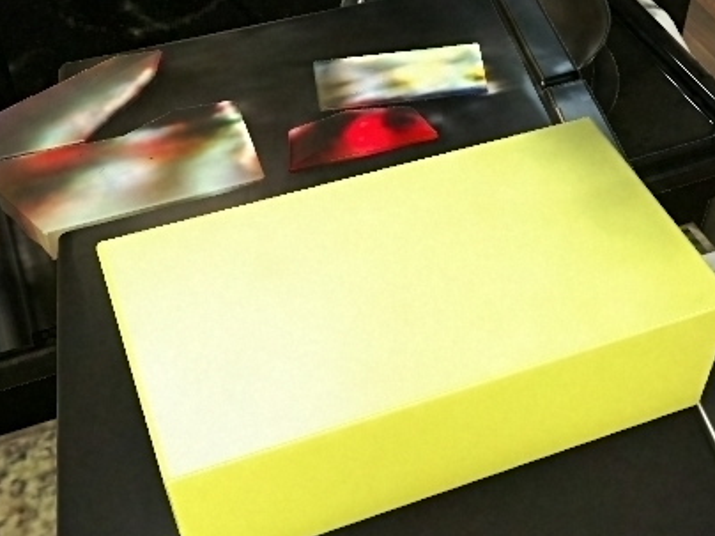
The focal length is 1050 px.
depth from camera for the white rectangular block @ (x=418, y=75)
Roughly is fine.
47 centimeters.
how about the yellow block @ (x=310, y=359), is it farther than 20 centimeters from the camera
Yes.
What distance separates the flat angular slab @ (x=7, y=133) from the camera? Roughly is fine.
45 centimeters.
Guess how far the flat mottled slab @ (x=222, y=154) is from the lens. Roughly is fine.
43 centimeters.
Estimate the distance that separates the white rectangular block @ (x=418, y=75) and the flat mottled slab @ (x=222, y=154). Roughly is fine.
10 centimeters.
